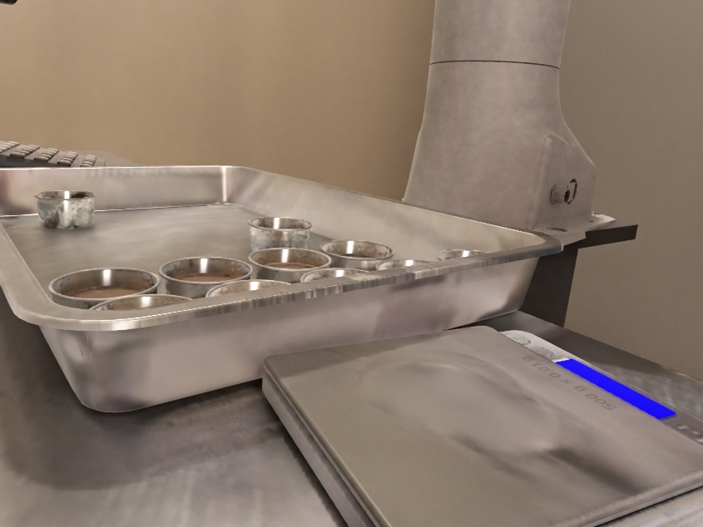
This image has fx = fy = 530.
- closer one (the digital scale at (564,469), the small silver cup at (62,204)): digital scale
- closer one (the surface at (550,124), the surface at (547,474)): surface at (547,474)
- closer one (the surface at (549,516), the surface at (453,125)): surface at (549,516)
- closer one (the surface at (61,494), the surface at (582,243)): surface at (61,494)
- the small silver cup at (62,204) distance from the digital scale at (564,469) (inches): 14.9
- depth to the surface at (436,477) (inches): 5.1
